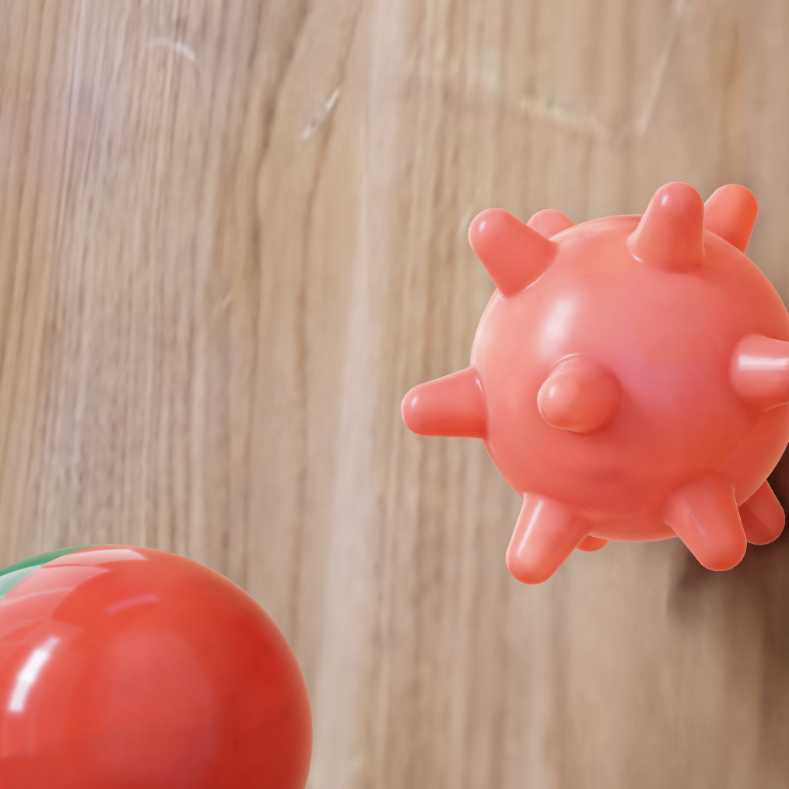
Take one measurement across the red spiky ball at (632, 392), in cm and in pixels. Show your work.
Physical size ≈ 4.9 cm
Edges: (620, 214), (643, 541)
Size in pixels = sqrt((643 - 620)^2 + (541 - 214)^2) = 328 px
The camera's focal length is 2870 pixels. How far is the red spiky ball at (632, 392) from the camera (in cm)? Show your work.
Depth = focal length * physical size / size in pixels = 2870 * 4.9 / 328 = 42.9 cm
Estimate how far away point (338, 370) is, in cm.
55.1
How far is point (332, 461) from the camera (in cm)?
54.8
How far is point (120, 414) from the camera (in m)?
0.605
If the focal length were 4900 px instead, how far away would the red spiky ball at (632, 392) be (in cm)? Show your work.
Depth = focal length * physical size / size in pixels = 4900 * 4.9 / 328 = 73.2 cm
